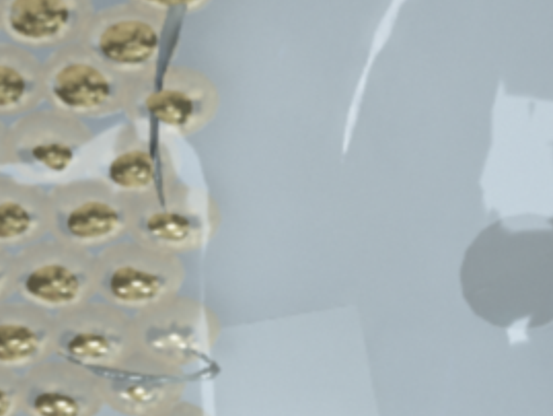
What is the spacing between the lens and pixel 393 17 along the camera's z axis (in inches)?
2.71

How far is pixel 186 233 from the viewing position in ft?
0.234

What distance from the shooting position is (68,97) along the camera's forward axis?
0.226ft

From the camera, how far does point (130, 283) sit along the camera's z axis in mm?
72

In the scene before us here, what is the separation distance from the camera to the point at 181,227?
0.234 feet

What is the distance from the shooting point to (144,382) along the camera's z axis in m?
0.074
